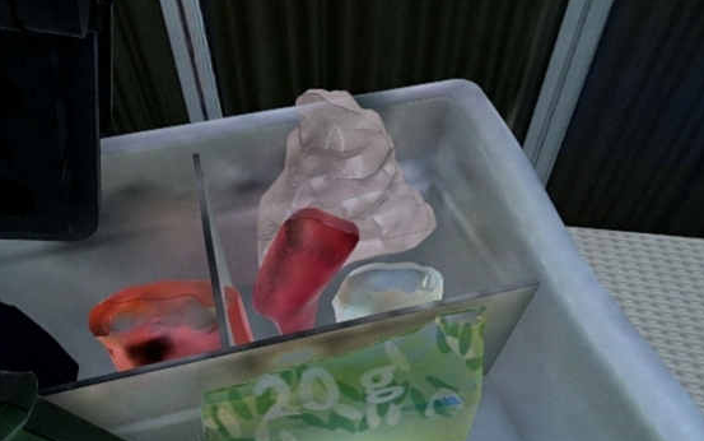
Distance from camera to point [553, 14] minus distance to the yellow green printed packet at pixel [422, 384]: what is it? Answer in inches. 18.8 inches.
Distance from camera to point [205, 137] minus distance to point [618, 408]: what is it? Answer in inches. 0.9 inches.
what's the real distance the yellow green printed packet at pixel [422, 384] to point [18, 228]
Answer in inches. 2.8 inches.
Point [553, 14] to point [101, 65], how far? Answer in inches. 22.6 inches.
How much further away from here is point [112, 172] than point [18, 228]? Answer in inches. 1.3 inches.
distance from point [205, 137] to point [112, 172]? Answer in inches. 0.9 inches.
Give me the depth of point [101, 65]. Answer in inches. 3.9 inches.
From where this photo was taken, how far away is point [619, 379]? Answer in inches. 3.1 inches.
